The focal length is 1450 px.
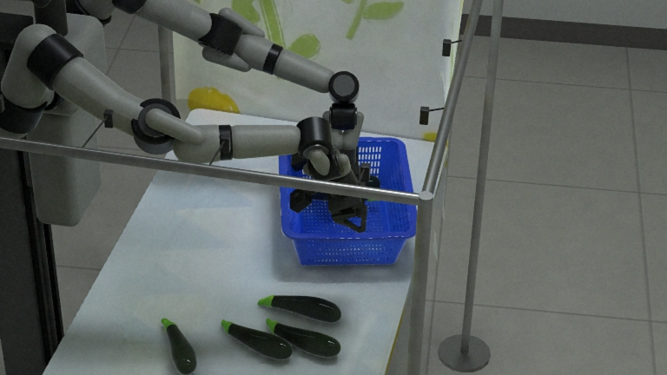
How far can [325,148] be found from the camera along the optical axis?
2.590 meters

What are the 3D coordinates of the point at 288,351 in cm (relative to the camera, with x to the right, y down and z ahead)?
(-8.5, 31.1, 275.3)

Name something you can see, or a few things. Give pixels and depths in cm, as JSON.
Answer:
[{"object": "eggplant", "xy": [312, 338], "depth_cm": 276.8}]

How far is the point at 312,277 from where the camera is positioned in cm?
298.3

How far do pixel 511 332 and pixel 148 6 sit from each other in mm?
1557

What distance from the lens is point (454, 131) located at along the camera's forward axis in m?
4.760

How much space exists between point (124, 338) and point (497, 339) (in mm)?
1404

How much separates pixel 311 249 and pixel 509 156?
71.17 inches

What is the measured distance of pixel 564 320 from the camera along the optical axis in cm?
400.0

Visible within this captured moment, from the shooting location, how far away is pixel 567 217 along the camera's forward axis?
14.398 feet

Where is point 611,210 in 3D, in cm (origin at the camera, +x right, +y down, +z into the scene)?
(85.0, 7.0, 442.2)

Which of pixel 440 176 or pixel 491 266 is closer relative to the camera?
pixel 440 176

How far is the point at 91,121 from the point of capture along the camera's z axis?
294.8 centimetres

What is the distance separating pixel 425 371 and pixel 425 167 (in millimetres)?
737

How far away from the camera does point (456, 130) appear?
15.633 feet

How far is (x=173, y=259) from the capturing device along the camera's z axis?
3020mm

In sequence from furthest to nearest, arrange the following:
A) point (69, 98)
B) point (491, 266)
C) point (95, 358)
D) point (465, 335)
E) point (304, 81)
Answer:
point (491, 266) > point (465, 335) > point (304, 81) > point (95, 358) > point (69, 98)

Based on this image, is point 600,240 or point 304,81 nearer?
point 304,81
